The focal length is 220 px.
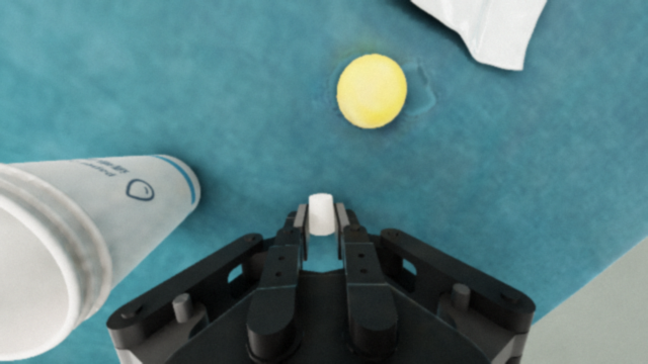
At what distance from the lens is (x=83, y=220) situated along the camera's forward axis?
8.0 cm

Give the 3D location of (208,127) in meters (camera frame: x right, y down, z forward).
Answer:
(-0.084, -0.039, 0.160)

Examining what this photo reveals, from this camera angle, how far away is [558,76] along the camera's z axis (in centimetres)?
15.4

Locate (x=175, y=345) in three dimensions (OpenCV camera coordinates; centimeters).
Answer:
(-4.4, 4.8, 6.5)

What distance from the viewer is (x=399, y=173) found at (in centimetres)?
17.1

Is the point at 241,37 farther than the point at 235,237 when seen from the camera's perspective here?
No

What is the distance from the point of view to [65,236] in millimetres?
75

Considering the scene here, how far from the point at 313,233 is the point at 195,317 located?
0.271 ft

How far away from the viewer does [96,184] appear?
0.094m

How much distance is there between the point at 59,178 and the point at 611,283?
6.113 feet

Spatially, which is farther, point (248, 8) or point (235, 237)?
point (235, 237)

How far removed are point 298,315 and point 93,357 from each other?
298 millimetres

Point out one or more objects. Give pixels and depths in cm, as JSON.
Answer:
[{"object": "yellow round toy", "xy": [357, 97], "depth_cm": 13.7}]

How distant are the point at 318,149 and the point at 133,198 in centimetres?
11.1

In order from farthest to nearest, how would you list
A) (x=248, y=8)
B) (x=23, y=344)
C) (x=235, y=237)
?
(x=235, y=237) → (x=248, y=8) → (x=23, y=344)

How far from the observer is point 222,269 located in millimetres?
88

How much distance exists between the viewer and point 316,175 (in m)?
0.171

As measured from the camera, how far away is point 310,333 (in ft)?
0.198
